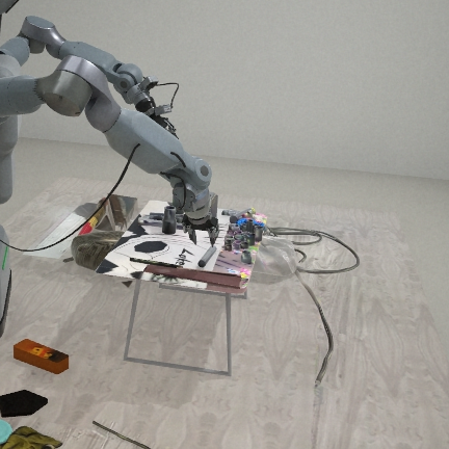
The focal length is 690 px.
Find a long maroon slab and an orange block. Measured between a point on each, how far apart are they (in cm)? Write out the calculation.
Long maroon slab: at (233, 283), depth ≈ 177.4 cm
Orange block: at (51, 364), depth ≈ 188.8 cm
Offset across the image ≈ 54.2 cm
Depth offset = 188.8 − 177.4 = 11.4 cm
Straight-line distance = √(offset across the image² + depth offset²) = √(54.2² + 11.4²) = 55.4 cm
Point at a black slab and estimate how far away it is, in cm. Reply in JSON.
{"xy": [30, 405], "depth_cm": 173.5}
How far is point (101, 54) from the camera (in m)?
2.347
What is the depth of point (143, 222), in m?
2.135
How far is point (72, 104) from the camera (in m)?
1.419
